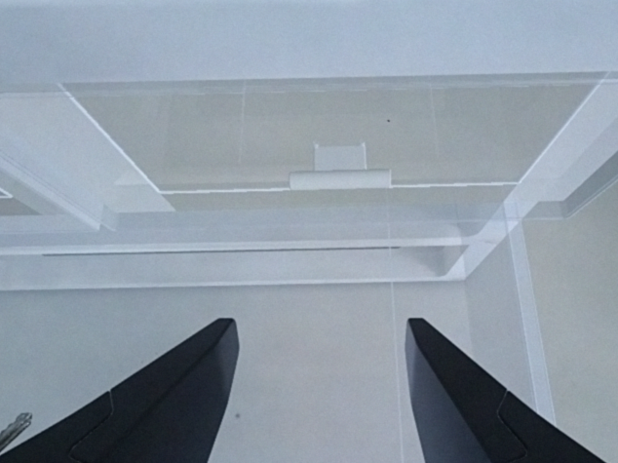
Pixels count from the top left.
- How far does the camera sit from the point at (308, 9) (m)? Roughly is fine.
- 0.07 meters
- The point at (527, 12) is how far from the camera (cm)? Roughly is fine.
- 7 centimeters
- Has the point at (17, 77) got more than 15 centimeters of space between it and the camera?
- No
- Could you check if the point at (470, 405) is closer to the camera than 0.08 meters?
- Yes
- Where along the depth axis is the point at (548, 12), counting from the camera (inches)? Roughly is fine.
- 3 inches
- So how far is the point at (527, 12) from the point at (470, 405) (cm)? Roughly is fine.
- 7 centimeters
